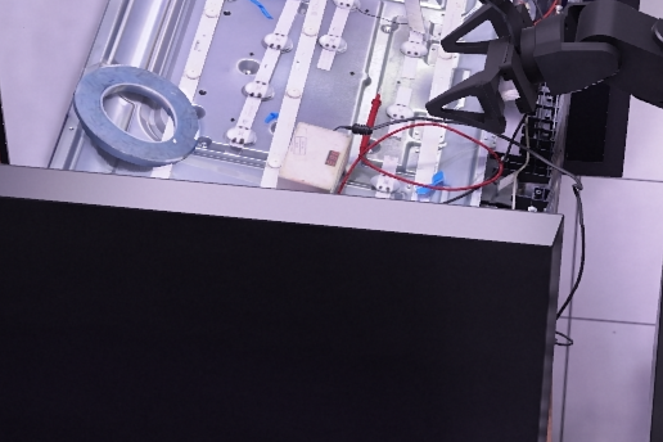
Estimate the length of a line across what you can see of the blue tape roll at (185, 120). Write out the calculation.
True size ≈ 13.3 cm
Edge pixels: (77, 85), (196, 145)
Apparent size = √((196 − 77)² + (145 − 85)²) = 133 px
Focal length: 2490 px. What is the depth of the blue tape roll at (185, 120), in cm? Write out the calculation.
Distance = focal length × true size / apparent size = 2490 × 13.3 / 133 = 249.0 cm
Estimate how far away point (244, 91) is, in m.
2.567
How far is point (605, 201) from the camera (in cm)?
361.7
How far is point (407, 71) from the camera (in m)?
2.620
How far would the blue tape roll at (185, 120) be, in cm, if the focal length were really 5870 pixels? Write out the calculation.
Distance = focal length × true size / apparent size = 5870 × 13.3 / 133 = 587.0 cm
